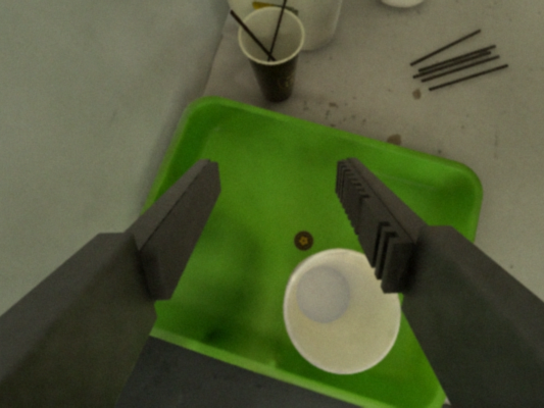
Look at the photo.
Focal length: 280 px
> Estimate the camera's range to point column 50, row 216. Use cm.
22.7 centimetres or so.
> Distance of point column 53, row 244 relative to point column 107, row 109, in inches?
Best guess: 4.7 inches.
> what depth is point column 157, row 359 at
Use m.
Depth: 0.335 metres.
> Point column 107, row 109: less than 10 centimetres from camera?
no
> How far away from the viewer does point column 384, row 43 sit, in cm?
Point column 384, row 43 sits about 39.4 centimetres away.
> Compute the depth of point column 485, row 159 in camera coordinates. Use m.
It's about 0.348 metres away.
